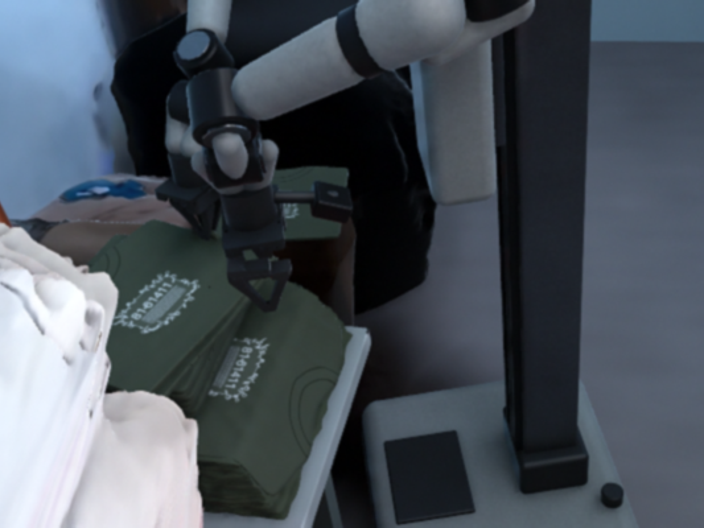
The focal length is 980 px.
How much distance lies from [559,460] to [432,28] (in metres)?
1.173

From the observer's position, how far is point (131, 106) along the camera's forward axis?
7.432ft

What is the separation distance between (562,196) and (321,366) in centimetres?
43.4

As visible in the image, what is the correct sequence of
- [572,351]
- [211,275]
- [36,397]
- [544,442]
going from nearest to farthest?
[36,397] → [211,275] → [572,351] → [544,442]

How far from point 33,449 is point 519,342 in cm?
100.6

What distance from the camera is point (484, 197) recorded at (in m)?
1.380

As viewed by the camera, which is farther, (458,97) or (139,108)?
(139,108)

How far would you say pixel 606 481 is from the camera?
1.839 metres

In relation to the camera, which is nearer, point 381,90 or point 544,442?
point 544,442

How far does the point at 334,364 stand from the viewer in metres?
1.372

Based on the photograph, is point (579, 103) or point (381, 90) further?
point (381, 90)

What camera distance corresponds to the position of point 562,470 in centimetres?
179.8

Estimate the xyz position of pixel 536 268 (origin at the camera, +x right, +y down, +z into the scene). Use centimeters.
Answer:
(28.8, 0.7, 151.8)

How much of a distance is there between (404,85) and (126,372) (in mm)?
1357

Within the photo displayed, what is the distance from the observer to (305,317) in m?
1.368

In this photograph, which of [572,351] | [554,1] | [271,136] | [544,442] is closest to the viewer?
[554,1]

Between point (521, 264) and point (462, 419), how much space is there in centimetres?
57.8

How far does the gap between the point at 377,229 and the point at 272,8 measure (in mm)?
671

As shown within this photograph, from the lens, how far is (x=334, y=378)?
1.358 metres

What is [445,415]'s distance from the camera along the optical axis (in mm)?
2011

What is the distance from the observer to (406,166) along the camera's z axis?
2227mm

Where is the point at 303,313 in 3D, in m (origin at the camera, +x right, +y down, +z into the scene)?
(-0.069, 0.070, 1.369)

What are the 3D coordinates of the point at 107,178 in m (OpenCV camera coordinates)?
(-0.559, -0.195, 2.231)
